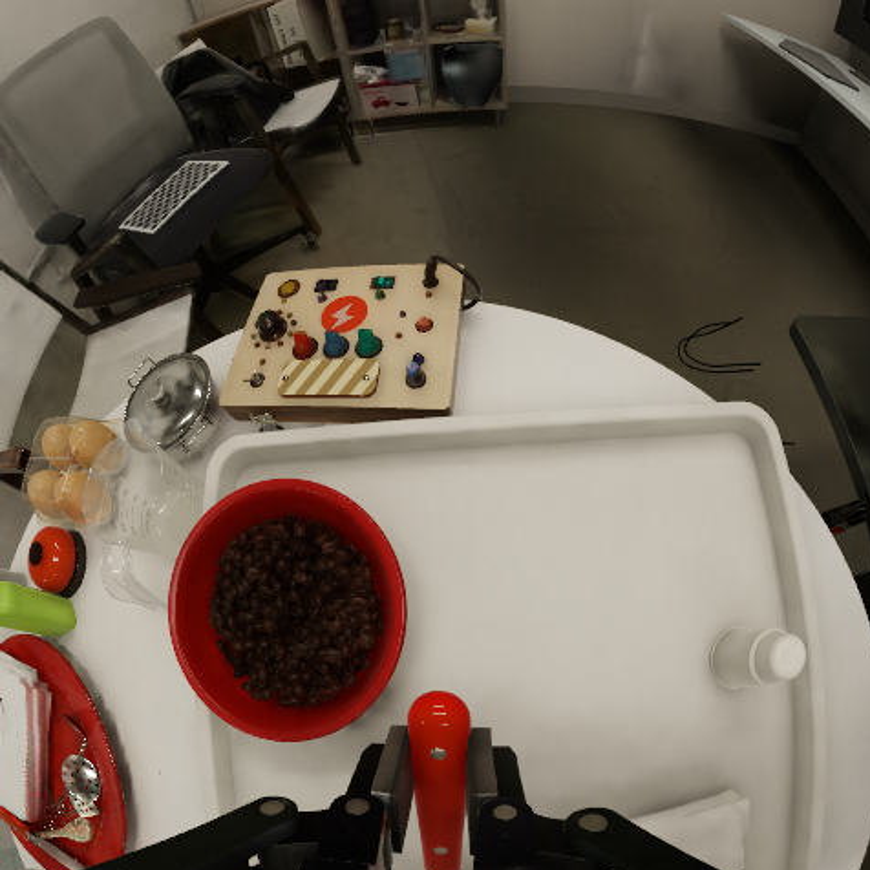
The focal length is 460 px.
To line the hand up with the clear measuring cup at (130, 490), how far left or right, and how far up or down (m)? 0.264 meters left / 0.074 meters up.
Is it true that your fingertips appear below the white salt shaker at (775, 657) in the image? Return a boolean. True.
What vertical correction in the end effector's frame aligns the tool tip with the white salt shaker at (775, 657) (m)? 0.020 meters down.
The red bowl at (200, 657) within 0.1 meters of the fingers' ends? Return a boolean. False
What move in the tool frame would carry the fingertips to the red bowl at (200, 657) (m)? 0.166 meters left / 0.032 meters down / 0.125 meters forward.
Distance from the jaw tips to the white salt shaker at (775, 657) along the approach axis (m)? 0.086 meters.
